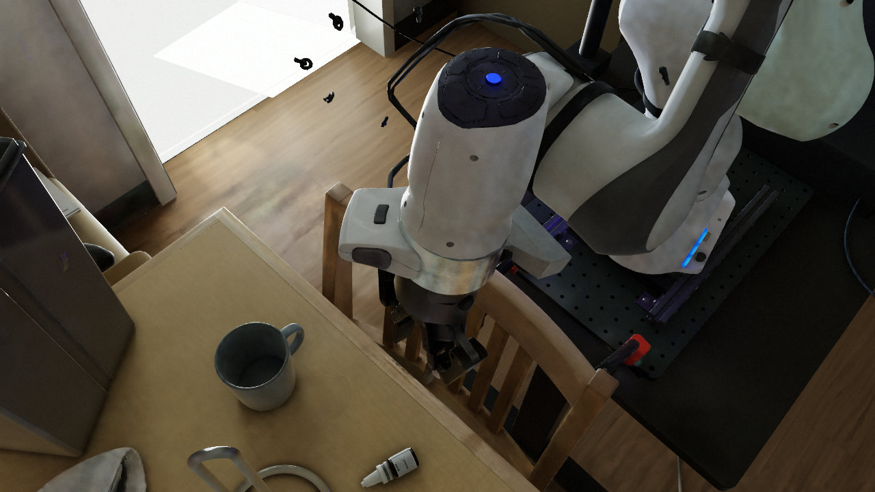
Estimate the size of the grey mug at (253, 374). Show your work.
Real size ≈ 10.9 cm
Opposite edges: (247, 406), (264, 322)
Apparent size = sqrt((264 - 247)^2 + (406 - 322)^2) = 86 px
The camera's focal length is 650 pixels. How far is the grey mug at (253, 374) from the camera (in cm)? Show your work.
Depth = focal length * real size / apparent size = 650 * 10.9 / 86 = 82.4 cm
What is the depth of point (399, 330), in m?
0.66
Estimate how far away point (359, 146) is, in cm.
211.2
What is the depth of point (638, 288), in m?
0.93
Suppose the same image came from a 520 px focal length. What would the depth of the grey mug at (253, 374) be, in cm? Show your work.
Depth = focal length * real size / apparent size = 520 * 10.9 / 86 = 65.9 cm
